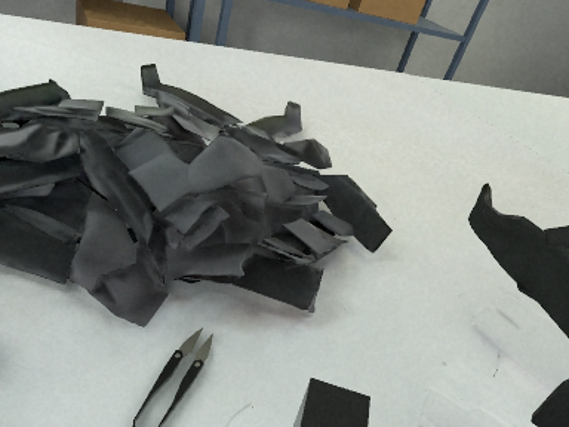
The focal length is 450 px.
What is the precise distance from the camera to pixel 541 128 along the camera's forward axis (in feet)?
4.540

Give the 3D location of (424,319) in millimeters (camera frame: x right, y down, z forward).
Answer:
(154, 117, 497)

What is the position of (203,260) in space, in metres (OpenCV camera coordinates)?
(-0.069, 0.040, 0.386)

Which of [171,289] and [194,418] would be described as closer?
[194,418]

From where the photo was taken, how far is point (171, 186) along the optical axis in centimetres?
40.9

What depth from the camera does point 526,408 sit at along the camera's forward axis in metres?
0.430

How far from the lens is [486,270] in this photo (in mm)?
616

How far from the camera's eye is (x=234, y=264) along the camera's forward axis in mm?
376

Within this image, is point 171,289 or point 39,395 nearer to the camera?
point 39,395

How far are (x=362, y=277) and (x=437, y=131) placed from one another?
67.0 centimetres

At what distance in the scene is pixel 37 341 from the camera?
35.4 centimetres

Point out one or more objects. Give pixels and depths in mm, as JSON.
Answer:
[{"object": "black thread snips", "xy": [172, 368], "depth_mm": 356}, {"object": "dark fabric scraps", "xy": [102, 255], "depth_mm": 384}]

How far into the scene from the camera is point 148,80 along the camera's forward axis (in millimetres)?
783

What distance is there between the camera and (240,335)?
41.1 cm

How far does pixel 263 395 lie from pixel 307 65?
104.4 centimetres

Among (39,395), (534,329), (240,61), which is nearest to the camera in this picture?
(39,395)

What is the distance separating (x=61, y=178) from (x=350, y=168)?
466mm

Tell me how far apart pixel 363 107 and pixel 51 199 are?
785 mm
